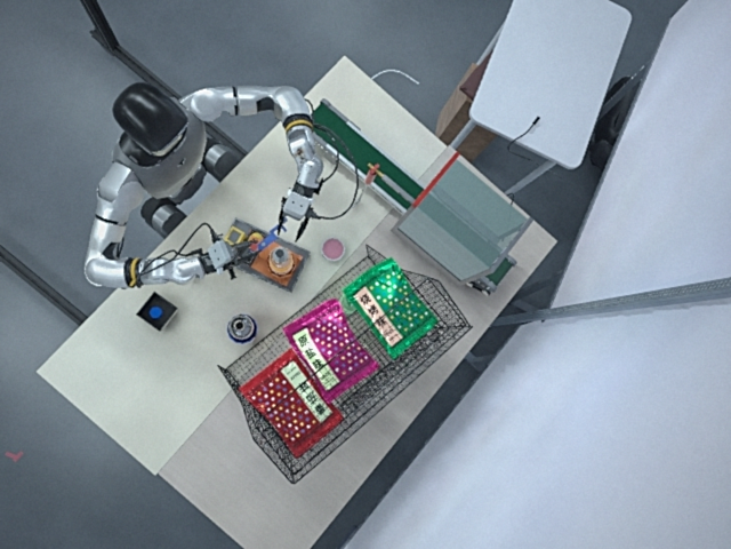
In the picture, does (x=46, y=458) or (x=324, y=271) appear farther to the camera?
(x=46, y=458)

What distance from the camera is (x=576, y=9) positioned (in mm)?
2063

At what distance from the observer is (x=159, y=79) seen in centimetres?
235.9

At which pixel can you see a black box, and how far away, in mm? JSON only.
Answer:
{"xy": [161, 325], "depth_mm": 1592}

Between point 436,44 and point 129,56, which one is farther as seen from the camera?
point 436,44

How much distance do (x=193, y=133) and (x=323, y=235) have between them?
464 millimetres

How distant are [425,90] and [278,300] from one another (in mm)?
1406

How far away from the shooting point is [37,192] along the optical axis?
235.5 centimetres

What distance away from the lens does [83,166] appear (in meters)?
2.39

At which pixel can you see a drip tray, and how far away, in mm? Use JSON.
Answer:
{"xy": [288, 288], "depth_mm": 1651}

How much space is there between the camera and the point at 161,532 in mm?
2253

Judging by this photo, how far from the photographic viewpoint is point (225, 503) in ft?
5.11

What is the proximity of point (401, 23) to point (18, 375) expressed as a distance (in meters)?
2.11

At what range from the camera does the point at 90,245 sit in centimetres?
135.8

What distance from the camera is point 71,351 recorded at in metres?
1.56

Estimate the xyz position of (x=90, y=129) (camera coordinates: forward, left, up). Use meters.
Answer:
(2.415, 1.097, 0.577)

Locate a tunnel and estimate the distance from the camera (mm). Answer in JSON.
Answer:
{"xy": [463, 209], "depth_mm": 1448}

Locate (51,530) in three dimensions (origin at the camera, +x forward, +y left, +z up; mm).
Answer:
(2203, 1142, -930)

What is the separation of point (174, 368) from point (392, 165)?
0.80 meters

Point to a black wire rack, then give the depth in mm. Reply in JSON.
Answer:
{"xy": [432, 336], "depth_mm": 1532}

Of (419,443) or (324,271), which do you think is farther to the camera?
(419,443)
